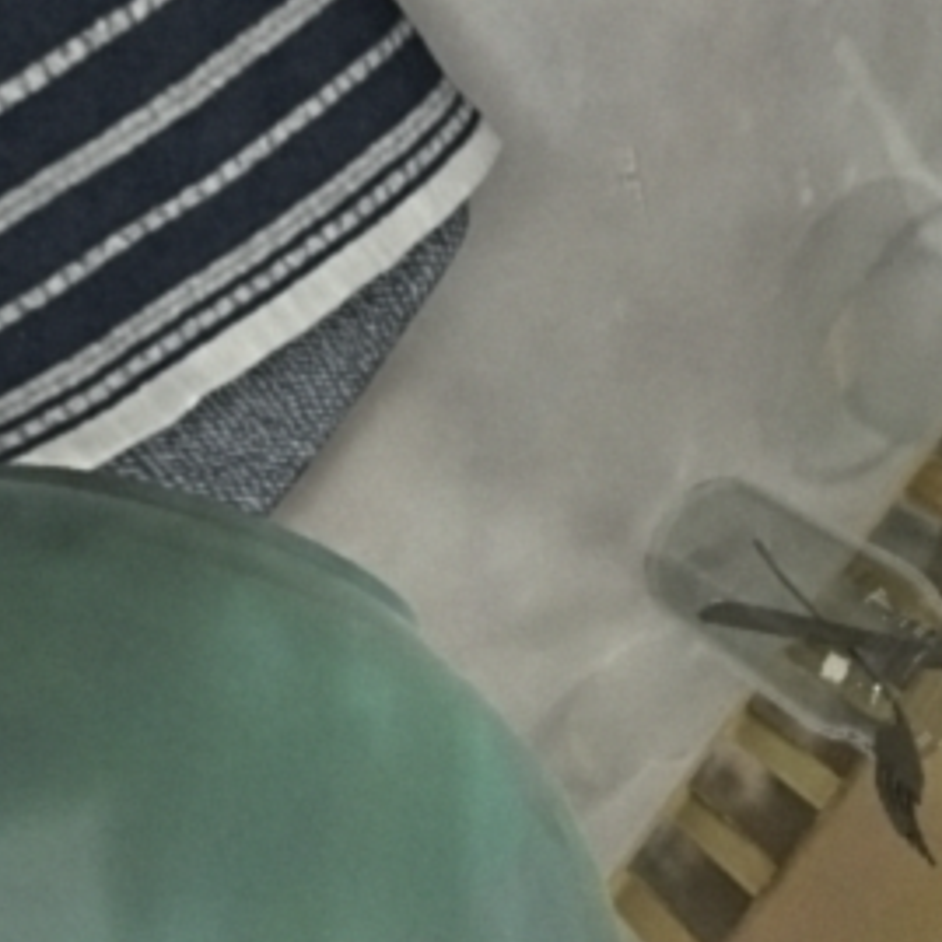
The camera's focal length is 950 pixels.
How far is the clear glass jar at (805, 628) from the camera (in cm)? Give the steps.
Real size ≈ 7.5 cm
Endpoints: (760, 690), (870, 543)
Size in pixels = √((870 - 760)² + (690 - 543)²) = 184 px
Depth = focal length · real size / size in pixels = 950 · 7.5 / 184 = 38.7 cm
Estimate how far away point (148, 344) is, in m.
0.244
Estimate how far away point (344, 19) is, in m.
0.247
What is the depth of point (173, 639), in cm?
7.1
